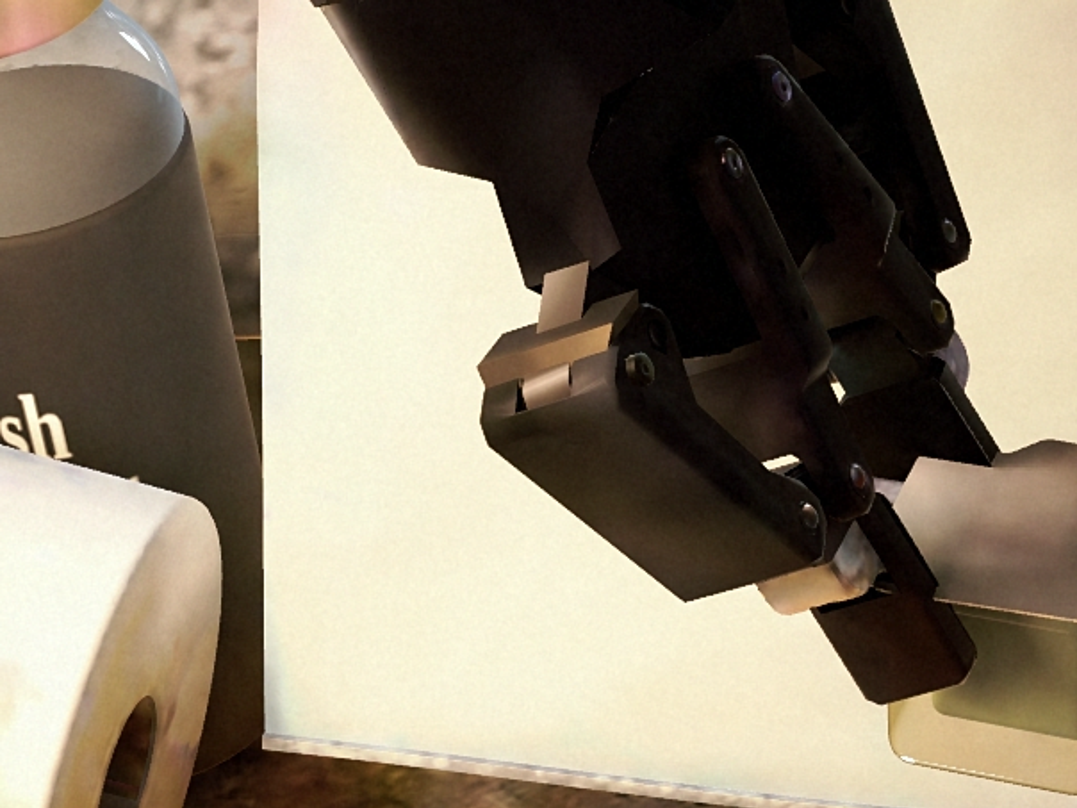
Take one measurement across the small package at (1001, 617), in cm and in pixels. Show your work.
Actual size ≈ 5.9 cm
Edges: (977, 777), (1029, 444)
Apparent size = √((1029 - 977)² + (777 - 444)²) = 337 px
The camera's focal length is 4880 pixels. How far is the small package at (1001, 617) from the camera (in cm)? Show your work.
Distance = focal length × actual size / apparent size = 4880 × 5.9 / 337 = 85.4 cm
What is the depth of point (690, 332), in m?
0.80
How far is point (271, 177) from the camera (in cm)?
104.1
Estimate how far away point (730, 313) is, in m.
0.80
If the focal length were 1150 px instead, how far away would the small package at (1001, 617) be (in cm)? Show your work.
Distance = focal length × actual size / apparent size = 1150 × 5.9 / 337 = 20.1 cm
